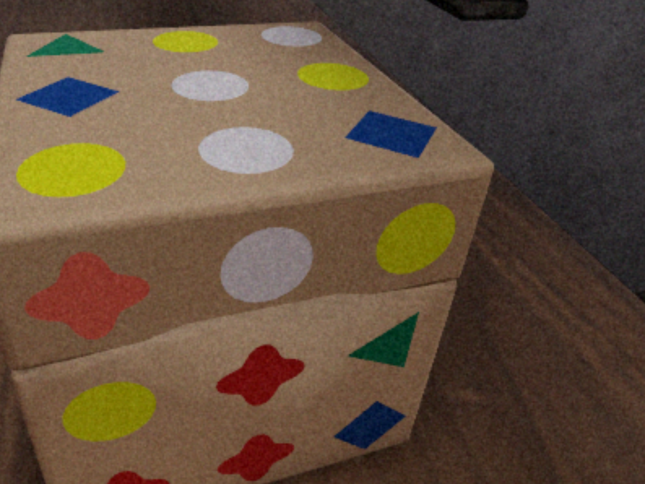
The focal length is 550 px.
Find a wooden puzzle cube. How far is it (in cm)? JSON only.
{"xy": [238, 275], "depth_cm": 6.0}
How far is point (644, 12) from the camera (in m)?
0.974
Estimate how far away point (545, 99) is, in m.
1.024
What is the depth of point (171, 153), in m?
0.061
